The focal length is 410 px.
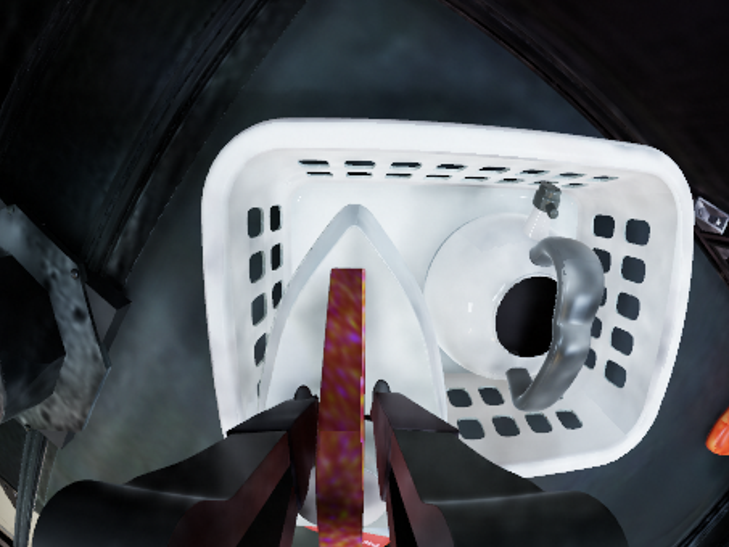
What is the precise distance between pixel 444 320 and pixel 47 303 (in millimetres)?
301

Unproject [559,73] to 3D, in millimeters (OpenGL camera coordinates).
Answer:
(146, 148, -253)

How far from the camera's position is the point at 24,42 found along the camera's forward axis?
0.233 meters

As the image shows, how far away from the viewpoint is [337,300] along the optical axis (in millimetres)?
106

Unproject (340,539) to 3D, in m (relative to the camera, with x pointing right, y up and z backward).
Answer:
(-0.005, -0.059, -0.077)

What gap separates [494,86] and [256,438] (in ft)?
0.952

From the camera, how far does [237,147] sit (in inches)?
6.77

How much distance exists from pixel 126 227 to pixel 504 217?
28.9 cm

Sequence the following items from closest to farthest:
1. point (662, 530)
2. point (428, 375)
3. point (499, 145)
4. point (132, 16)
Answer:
point (428, 375), point (499, 145), point (132, 16), point (662, 530)

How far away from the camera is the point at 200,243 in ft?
0.961

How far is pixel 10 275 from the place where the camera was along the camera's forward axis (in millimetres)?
231

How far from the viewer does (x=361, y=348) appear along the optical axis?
9.5cm

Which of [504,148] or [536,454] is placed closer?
[504,148]

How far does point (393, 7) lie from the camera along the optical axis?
259 millimetres

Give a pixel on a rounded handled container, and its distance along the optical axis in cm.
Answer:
(510,304), 28.8 cm

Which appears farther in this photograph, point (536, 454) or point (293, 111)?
point (293, 111)

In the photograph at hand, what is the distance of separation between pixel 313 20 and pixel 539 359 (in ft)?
0.943

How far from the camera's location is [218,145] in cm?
27.7
